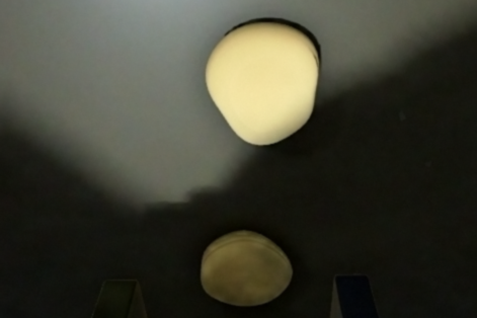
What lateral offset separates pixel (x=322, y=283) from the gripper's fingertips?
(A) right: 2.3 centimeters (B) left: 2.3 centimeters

(A) right: 2.3 centimeters

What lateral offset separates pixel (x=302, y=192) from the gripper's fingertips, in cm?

right: 1.5 centimeters

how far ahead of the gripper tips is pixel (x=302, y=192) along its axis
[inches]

0.7 inches

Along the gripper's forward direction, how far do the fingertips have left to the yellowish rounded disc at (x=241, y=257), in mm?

10 millimeters

